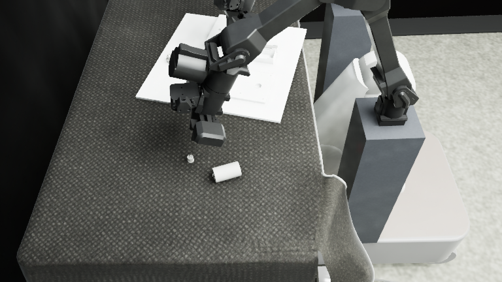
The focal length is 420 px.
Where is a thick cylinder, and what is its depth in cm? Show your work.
Pixel: (233, 169)
Edges: (212, 175), (240, 168)
Span in pixels = sqrt((240 - 212)^2 + (175 - 168)^2) = 29 px
Physical span: about 6.3 cm
Depth = focal length * physical span / span in pixels = 420 * 6.3 / 29 = 91.2 cm
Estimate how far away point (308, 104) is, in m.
1.069
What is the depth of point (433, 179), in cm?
157.9
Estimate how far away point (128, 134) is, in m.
1.015
